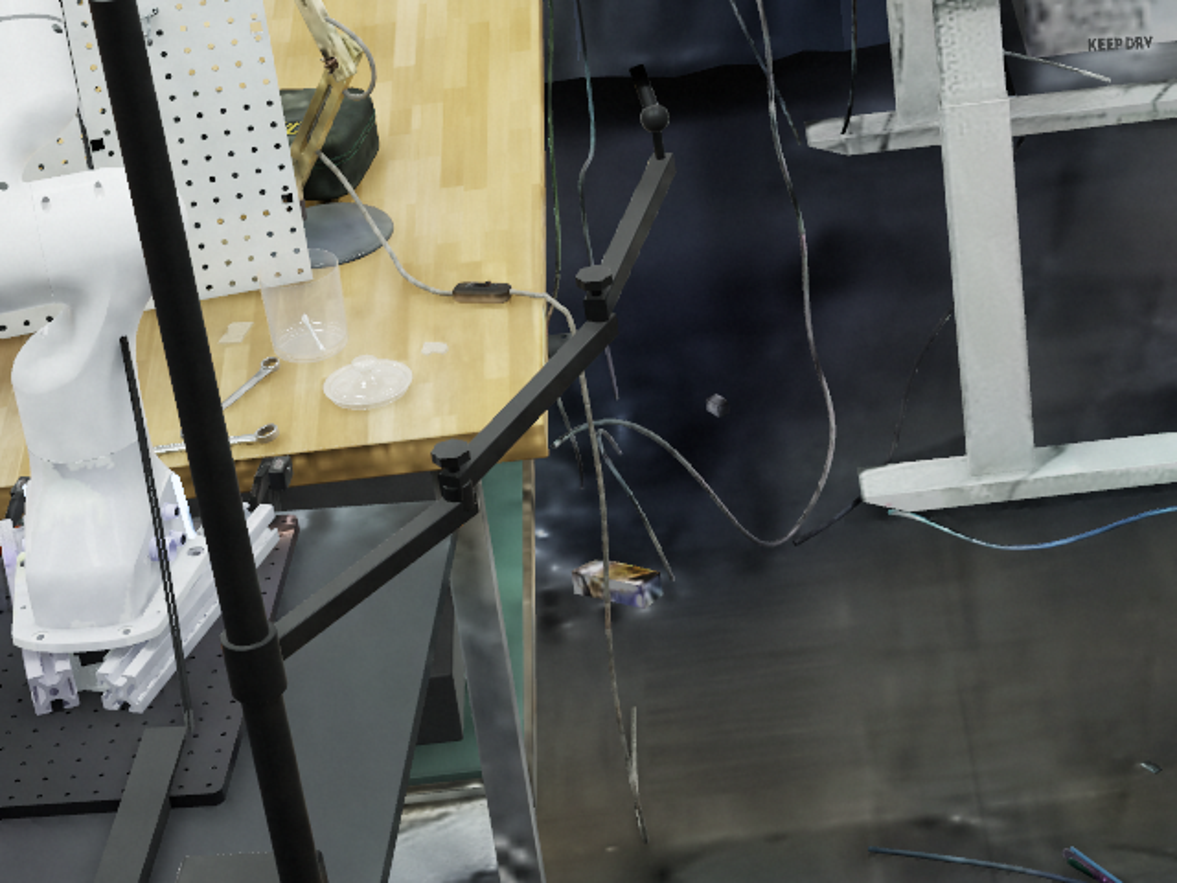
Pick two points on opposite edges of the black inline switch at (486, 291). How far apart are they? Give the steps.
True size ~ 6.3 cm
Opposite edges: (452, 291), (509, 291)
Size in pixels = 509 - 452 = 57 px
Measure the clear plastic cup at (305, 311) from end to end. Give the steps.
True size ~ 12.6 cm
Opposite edges: (293, 250), (316, 362)
Size in pixels = sqrt((316 - 293)**2 + (362 - 250)**2) = 114 px
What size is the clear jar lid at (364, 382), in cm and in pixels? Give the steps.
True size ~ 9.3 cm
Opposite edges: (323, 382), (410, 382)
Size in pixels = 410 - 323 = 87 px
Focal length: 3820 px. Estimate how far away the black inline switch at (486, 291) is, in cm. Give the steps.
Distance = focal length * true size / size in pixels = 3820 * 6.3 / 57 = 422.2 cm
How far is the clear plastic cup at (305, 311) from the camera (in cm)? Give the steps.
Distance = focal length * true size / size in pixels = 3820 * 12.6 / 114 = 422.2 cm
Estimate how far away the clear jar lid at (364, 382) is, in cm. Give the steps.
Distance = focal length * true size / size in pixels = 3820 * 9.3 / 87 = 408.3 cm
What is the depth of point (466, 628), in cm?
401.1
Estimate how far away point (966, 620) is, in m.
4.809
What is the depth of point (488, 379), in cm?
396.3
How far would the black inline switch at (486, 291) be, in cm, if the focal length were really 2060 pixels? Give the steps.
Distance = focal length * true size / size in pixels = 2060 * 6.3 / 57 = 227.7 cm
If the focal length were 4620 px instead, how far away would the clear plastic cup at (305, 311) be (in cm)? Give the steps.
Distance = focal length * true size / size in pixels = 4620 * 12.6 / 114 = 510.6 cm
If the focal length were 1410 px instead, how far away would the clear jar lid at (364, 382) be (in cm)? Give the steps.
Distance = focal length * true size / size in pixels = 1410 * 9.3 / 87 = 150.7 cm
